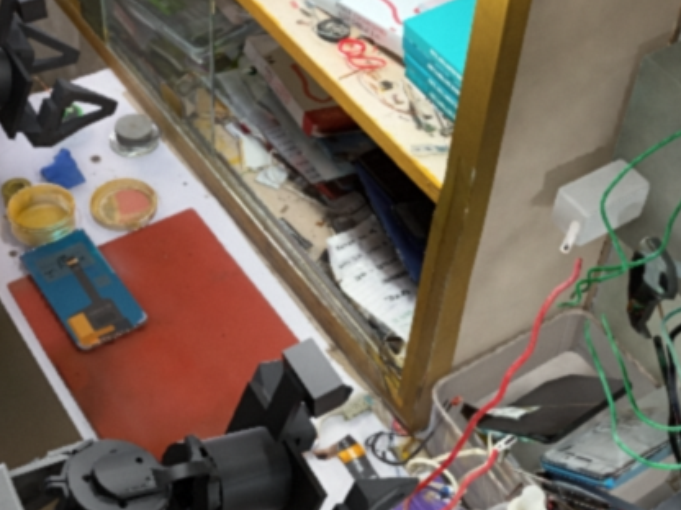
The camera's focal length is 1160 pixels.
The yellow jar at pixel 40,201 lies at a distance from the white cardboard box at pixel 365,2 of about 39.9 cm.
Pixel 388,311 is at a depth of 105.8 cm.
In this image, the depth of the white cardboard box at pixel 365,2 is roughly 100.5 cm.
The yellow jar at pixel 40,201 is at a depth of 117.2 cm.
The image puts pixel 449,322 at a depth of 91.2 cm.
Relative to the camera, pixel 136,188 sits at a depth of 120.1 cm.
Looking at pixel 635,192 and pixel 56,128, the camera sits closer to pixel 635,192.
